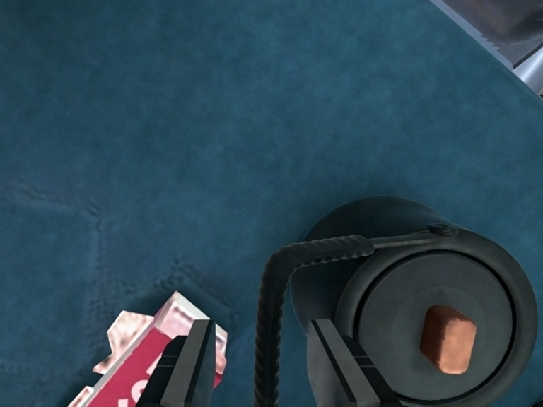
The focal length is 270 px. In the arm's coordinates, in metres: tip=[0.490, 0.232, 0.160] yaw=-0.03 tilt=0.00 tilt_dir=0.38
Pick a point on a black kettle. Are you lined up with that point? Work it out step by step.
Black kettle: pixel (368, 224)
Where the gripper would land: (255, 273)
Error right in the picture ≈ 0.047 m
Error up in the picture ≈ 0.038 m
Picture right, in the arm's axes = (cos(yaw), sin(yaw)) = (cos(-0.03), sin(-0.03)) = (1.000, -0.030)
Picture up, in the arm's axes = (-sin(yaw), cos(yaw)) = (0.030, 1.000)
Move = error right × picture right + error up × picture up = 0.047 × (1.000, -0.030) + 0.038 × (0.030, 1.000) = (0.048, 0.037) m
Target = tip + move = (0.490, 0.232) + (0.048, 0.037) = (0.538, 0.269) m
Length of the move = √(0.048² + 0.037²) = 0.061 m
Lined up (within 0.02 m)? 0.061 ≥ 0.02, so no
